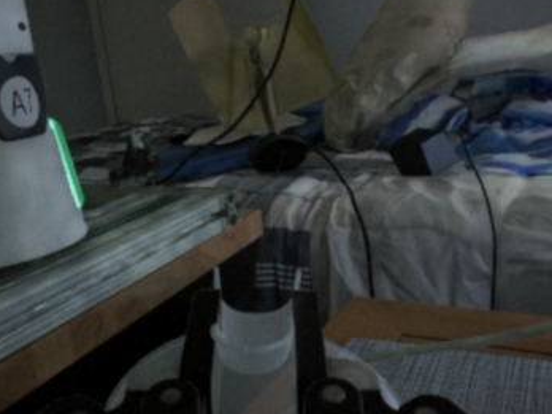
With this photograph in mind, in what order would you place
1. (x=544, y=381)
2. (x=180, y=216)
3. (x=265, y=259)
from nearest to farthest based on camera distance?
(x=544, y=381) → (x=180, y=216) → (x=265, y=259)

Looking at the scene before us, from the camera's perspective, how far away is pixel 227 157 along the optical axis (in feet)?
4.104

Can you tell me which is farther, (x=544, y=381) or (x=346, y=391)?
(x=544, y=381)

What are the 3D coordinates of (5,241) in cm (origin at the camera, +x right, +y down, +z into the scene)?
(-18.8, 2.4, 43.1)

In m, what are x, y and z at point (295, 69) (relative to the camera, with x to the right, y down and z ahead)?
(0.048, -0.335, 1.536)

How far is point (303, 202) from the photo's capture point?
1022mm

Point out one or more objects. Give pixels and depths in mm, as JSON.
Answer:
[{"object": "small box", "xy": [424, 154], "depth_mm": 1103}, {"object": "blue patterned towel", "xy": [492, 156], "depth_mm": 1151}]

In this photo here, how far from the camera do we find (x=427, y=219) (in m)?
0.917

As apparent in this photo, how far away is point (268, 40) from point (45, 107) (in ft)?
3.816

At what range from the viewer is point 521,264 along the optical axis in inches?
32.31

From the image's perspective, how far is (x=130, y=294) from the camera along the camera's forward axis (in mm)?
512

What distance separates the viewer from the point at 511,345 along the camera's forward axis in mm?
555

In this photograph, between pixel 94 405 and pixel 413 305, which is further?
pixel 413 305

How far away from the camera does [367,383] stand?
5.41 inches

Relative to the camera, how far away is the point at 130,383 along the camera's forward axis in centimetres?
13.7

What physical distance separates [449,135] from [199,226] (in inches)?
30.36

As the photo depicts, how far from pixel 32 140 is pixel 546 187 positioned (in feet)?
2.572

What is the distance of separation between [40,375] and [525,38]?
1.132 m
